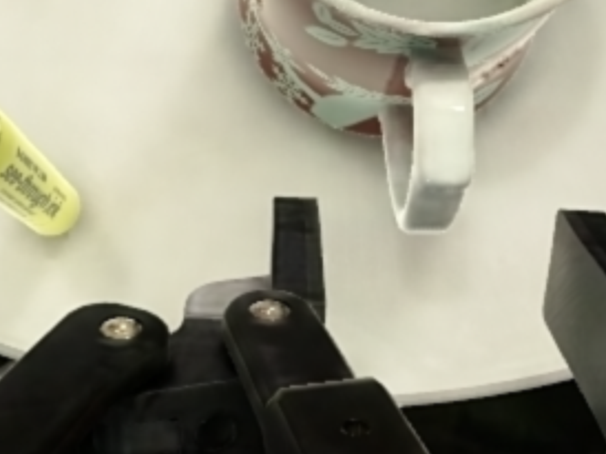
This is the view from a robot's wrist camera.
Query: Along the viewing direction, how far away is the surface at (107, 437)?
A) 1.7 inches B) 2.9 inches C) 7.7 inches D) 4.7 inches
Result: D
Query: Need to know the nearer one: the yellow marker at (29, 193) or the surface at (549, 344).
A) the surface at (549, 344) B) the yellow marker at (29, 193)
Result: B
Query: Out of the surface at (200, 353) and the surface at (175, 193), which one is the farther away?
A) the surface at (200, 353) B) the surface at (175, 193)
Result: B
